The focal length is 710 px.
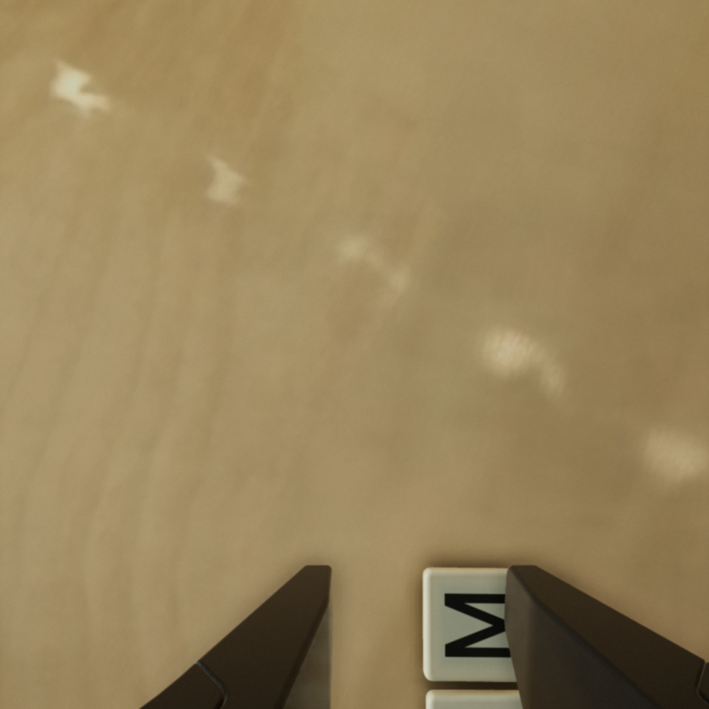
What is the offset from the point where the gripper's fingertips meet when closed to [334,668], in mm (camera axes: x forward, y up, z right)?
(19, -19, -13)

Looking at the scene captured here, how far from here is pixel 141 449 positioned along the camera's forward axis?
0.13 m

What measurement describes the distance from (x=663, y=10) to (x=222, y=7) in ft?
0.30

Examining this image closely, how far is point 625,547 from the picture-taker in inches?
5.12

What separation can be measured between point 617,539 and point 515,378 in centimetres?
3.4

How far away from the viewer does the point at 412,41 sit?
14.5 cm

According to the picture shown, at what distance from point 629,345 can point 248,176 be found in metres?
0.08

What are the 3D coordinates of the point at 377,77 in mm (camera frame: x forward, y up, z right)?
(144, 56, 5)

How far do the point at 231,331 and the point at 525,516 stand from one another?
0.07 m

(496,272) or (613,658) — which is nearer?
(613,658)

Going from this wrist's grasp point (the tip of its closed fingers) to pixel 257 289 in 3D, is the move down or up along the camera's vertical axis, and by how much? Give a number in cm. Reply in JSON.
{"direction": "up", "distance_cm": 4.9}

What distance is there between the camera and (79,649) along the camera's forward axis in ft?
0.41

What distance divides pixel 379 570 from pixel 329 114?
0.09m

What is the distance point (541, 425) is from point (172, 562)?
0.237ft

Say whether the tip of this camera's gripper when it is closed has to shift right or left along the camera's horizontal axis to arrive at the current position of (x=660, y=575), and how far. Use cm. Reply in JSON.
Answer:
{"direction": "right", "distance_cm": 4.6}

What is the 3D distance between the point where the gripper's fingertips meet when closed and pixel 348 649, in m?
0.03

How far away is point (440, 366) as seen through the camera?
13.5 cm

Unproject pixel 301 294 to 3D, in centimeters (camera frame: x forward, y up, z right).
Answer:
(13.7, 1.1, -1.0)

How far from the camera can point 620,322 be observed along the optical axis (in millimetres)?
136

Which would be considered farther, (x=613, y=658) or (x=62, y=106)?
(x=62, y=106)

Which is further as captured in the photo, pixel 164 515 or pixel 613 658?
pixel 164 515

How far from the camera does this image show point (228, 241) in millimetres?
138

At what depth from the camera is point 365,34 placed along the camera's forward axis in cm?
14.5

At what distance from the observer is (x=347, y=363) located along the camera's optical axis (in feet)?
0.44

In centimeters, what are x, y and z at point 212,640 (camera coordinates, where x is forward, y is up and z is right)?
(12.7, -5.1, -2.5)
